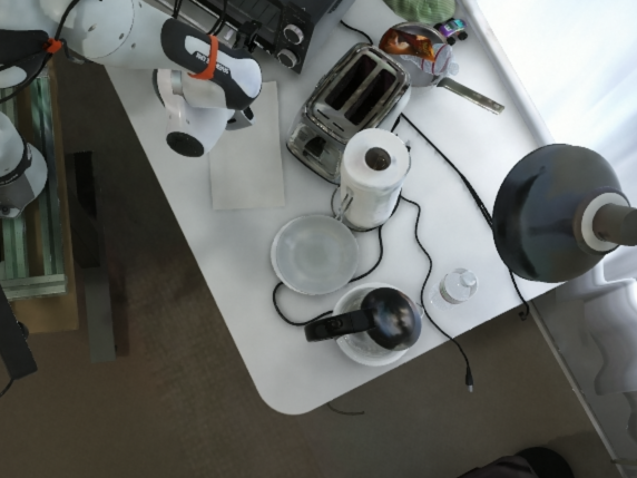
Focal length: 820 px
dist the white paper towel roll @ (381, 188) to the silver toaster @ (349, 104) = 23 cm.
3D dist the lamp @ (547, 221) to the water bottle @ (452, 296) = 46 cm.
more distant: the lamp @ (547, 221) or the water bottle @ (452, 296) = The water bottle.
